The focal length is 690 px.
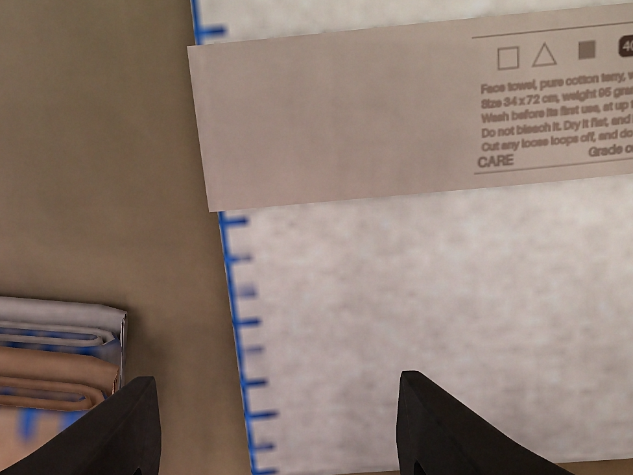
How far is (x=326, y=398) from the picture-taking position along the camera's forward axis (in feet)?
0.636

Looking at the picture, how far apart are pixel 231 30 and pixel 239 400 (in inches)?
4.57

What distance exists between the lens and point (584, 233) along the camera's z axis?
0.180 m

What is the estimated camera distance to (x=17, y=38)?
191mm

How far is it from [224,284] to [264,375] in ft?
0.111

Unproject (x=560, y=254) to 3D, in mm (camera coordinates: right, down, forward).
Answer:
(64, 4, 181)

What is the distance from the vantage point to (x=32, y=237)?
0.672ft

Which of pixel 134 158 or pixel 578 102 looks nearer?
pixel 578 102

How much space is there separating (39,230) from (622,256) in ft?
0.542

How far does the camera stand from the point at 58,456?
0.075m

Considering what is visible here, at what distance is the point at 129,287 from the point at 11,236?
1.48 inches

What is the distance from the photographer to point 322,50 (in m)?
0.166

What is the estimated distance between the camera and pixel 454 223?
17.9 cm

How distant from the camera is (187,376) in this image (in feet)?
0.714

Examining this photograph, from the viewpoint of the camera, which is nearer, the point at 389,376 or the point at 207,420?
the point at 389,376

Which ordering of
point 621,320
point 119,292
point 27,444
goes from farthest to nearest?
point 119,292 → point 621,320 → point 27,444

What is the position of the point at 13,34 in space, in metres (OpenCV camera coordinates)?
(-0.084, -0.056, 0.191)

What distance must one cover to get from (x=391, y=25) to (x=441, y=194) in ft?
0.144

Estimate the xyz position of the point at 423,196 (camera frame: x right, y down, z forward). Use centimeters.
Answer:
(2.8, -1.0, 17.7)

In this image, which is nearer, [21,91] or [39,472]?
[39,472]

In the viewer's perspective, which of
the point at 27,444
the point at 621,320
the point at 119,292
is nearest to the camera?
the point at 27,444

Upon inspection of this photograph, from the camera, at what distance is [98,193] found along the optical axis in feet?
0.665

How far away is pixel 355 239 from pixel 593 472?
12.6cm
